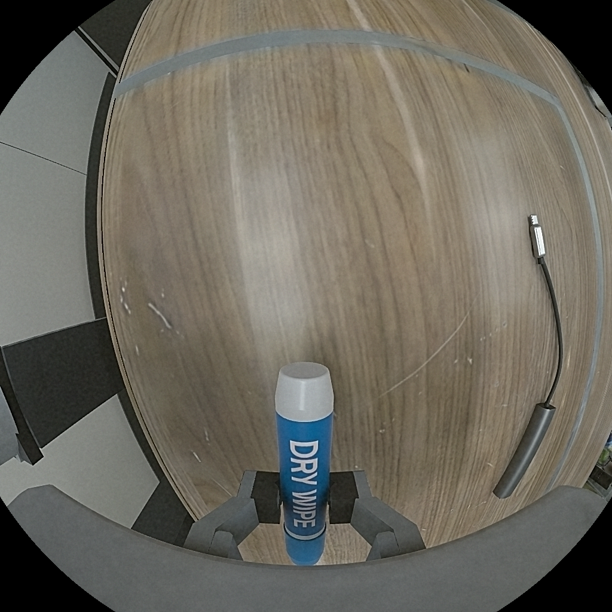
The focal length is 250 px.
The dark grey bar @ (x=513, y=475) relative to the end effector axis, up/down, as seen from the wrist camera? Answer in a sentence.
The gripper's vertical error to the dark grey bar @ (x=513, y=475), expressed in its own frame, is 9.8 cm down.

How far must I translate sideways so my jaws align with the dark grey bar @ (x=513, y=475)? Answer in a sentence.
Relative to the jaws, the side-to-side position of the dark grey bar @ (x=513, y=475) is 20.3 cm right.

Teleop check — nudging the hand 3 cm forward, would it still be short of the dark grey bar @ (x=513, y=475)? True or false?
True

